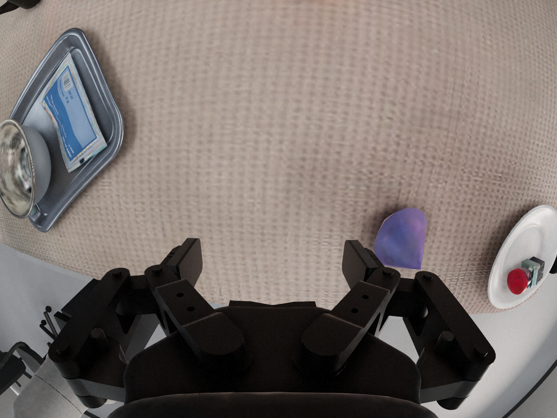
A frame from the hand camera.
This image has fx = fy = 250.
<question>Along the hand's own axes, what displacement gets it to the push button switch? Roughly is fine.</question>
<answer>right: 35 cm, down: 9 cm and forward: 5 cm</answer>
<question>up or down, gripper frame, gripper line to pixel (276, 284), how far
Roughly is fine.</question>
<answer>down: 10 cm</answer>
<question>How far is pixel (55, 188) from where the fingertips are? Roughly is fine.</question>
<answer>33 cm</answer>
<question>Fingertips to pixel (418, 211), what's the distance? Roughly is fine.</question>
<answer>17 cm</answer>
